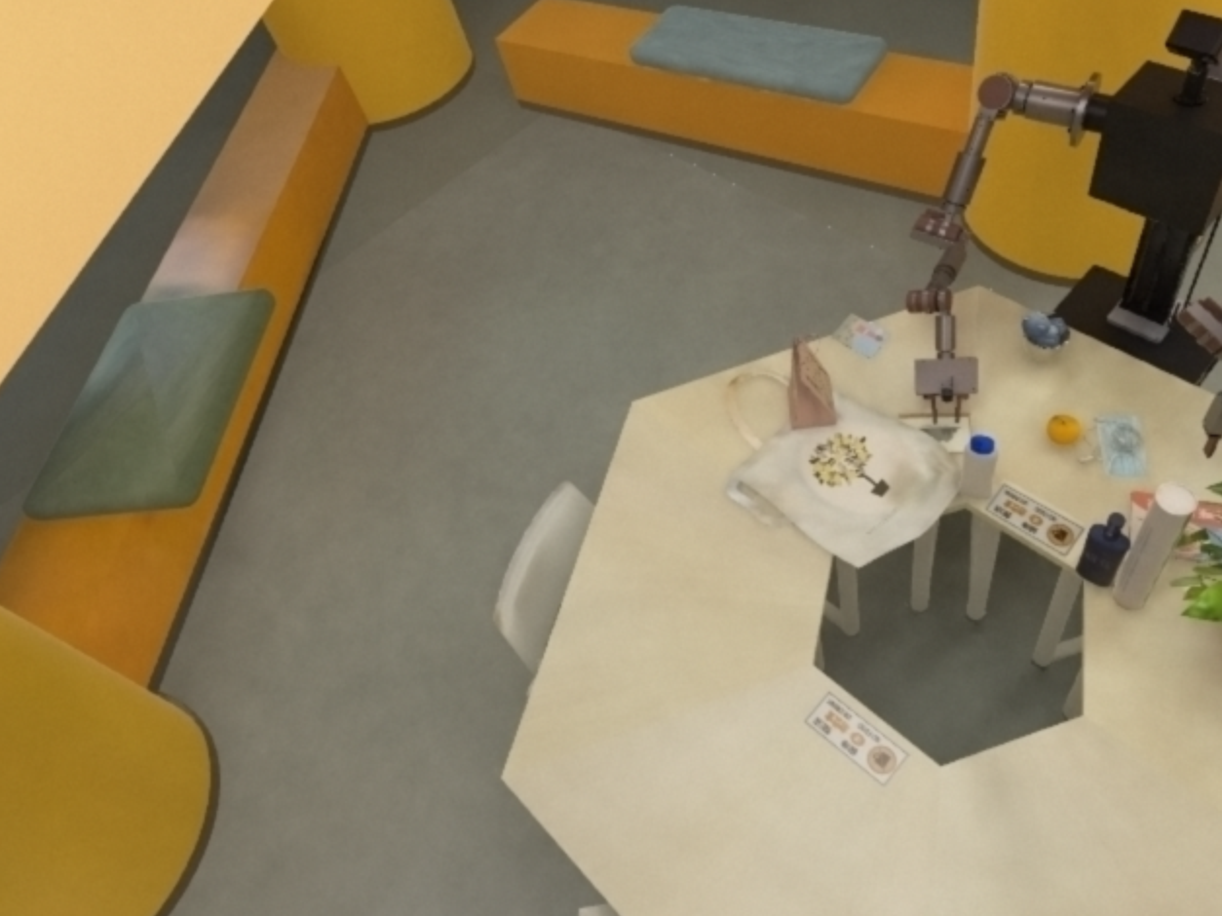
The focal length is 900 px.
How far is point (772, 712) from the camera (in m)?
1.864
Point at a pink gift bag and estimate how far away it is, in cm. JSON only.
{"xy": [813, 410], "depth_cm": 224.0}
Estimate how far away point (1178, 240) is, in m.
2.521
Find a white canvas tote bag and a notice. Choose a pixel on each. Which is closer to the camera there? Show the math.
White canvas tote bag: at (825, 484), depth ≈ 216.5 cm
Notice: at (827, 720), depth ≈ 183.6 cm
Depths: 183.6 < 216.5
Answer: notice
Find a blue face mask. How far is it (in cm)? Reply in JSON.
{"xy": [1135, 460], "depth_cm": 207.8}
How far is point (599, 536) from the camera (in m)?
2.185
